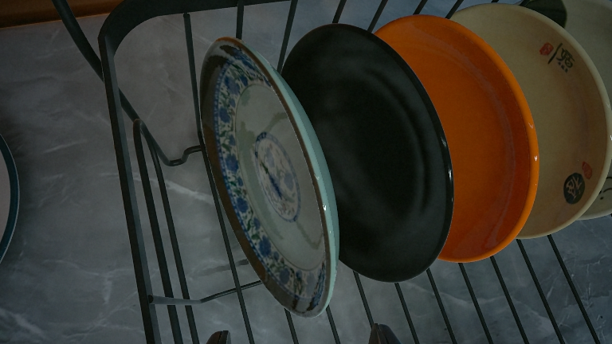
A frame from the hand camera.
Of point x=43, y=274 and point x=104, y=49, the one nearer the lens is point x=104, y=49.
The range from the camera to the pale green patterned plate at x=293, y=264 is 24.5 cm.
The distance between the lens and point x=335, y=56 is 23.4 cm.
The additional distance from the camera to point x=21, y=171, beyond point x=70, y=26, is 12.8 cm.
From the black dish rack at x=107, y=39 to the pale green patterned plate at x=293, y=264 it is 15.0 cm.
Point x=388, y=130 sits 22.6 cm from the camera.
Comparing point x=314, y=321 and the black dish rack at x=107, y=39, the smaller distance from the camera belongs to the black dish rack at x=107, y=39.
The Euclidean distance from point x=104, y=49 to point x=70, y=26 measures 1.5 cm.
